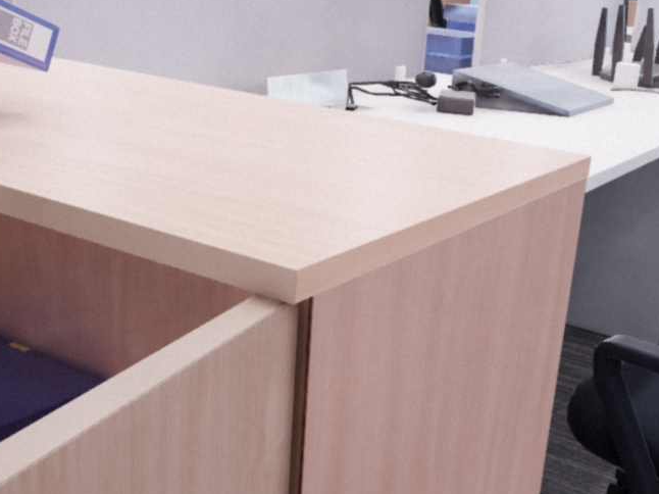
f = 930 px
Tell me whether point (236, 97) is closer to the camera than the power brick at (464, 107). -> Yep.
Estimate the real-world distance between point (363, 60) and the power brick at (464, 107). No need to be exact. -> Roughly 30cm.
How far would I have to move to get from point (40, 59) to point (223, 472) in a straight line? No need to be exact. -> Roughly 44cm.
Need depth of the grey-blue wedge-shaped box at (520, 81) from the camera. No need to be exact. -> Roughly 206cm.
Is it point (305, 44) or point (40, 59) that's closer to the camera? -> Point (40, 59).
